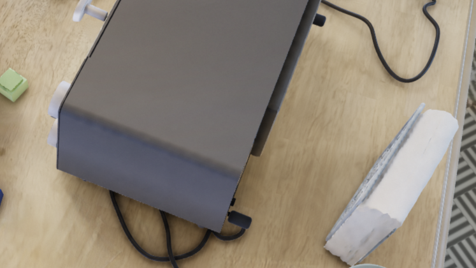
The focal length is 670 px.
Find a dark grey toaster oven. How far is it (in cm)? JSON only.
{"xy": [164, 39], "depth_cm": 73.9}
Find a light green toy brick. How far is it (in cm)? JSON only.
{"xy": [16, 85], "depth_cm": 92.1}
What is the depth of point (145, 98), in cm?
70.7
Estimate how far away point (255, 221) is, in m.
0.869
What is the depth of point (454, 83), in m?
0.958
